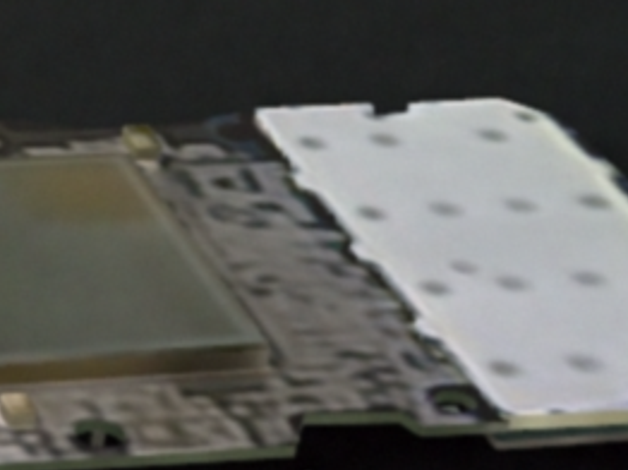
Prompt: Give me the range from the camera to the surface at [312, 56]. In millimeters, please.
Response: about 450 mm

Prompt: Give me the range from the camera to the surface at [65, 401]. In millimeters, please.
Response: about 354 mm

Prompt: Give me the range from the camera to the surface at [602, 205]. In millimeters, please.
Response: about 406 mm

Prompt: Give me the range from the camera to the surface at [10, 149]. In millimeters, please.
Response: about 399 mm

